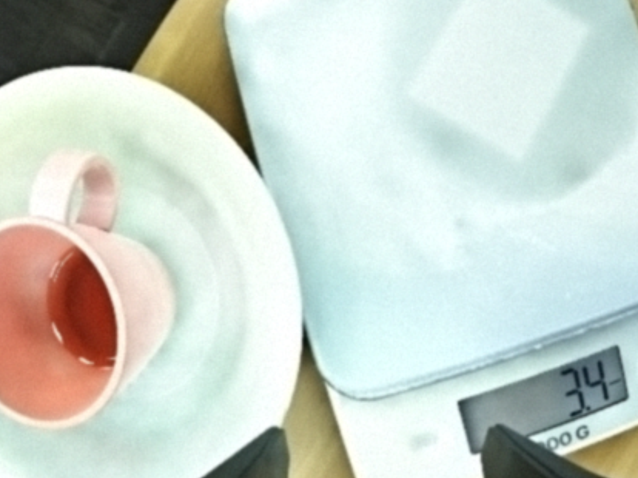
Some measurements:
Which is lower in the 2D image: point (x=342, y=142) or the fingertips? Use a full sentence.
In the 2D image, the fingertips appear lower than point (x=342, y=142).

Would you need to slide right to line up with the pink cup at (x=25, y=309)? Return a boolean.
False

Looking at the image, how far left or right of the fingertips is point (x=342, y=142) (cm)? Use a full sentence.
Seen from the wrist camera, point (x=342, y=142) is offset from the fingertips by 1.1 centimetres left.

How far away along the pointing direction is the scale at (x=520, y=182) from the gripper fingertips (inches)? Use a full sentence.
Looking down the gripper's axis, the fingertips are behind the scale at (x=520, y=182) by 3.8 inches.

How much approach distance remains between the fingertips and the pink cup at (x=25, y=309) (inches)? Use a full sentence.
The fingertips would draw level with the pink cup at (x=25, y=309) after a forward move of 2.6 inches.

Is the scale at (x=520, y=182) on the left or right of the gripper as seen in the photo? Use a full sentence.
To center on the scale at (x=520, y=182), the arm must translate right.

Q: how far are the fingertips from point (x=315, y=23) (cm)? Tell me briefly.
Point (x=315, y=23) sits 13.8 centimetres from the gripper's fingertips.

